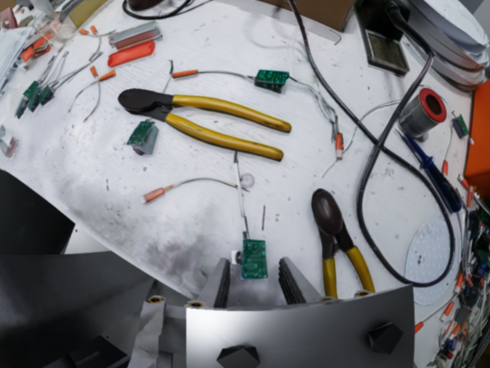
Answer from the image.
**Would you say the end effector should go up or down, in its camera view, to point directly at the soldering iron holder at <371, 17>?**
up

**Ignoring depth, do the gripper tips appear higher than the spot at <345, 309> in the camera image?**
yes

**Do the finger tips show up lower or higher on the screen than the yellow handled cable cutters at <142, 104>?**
lower

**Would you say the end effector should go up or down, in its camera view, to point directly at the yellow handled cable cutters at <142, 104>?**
up

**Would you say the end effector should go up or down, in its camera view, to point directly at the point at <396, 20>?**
up

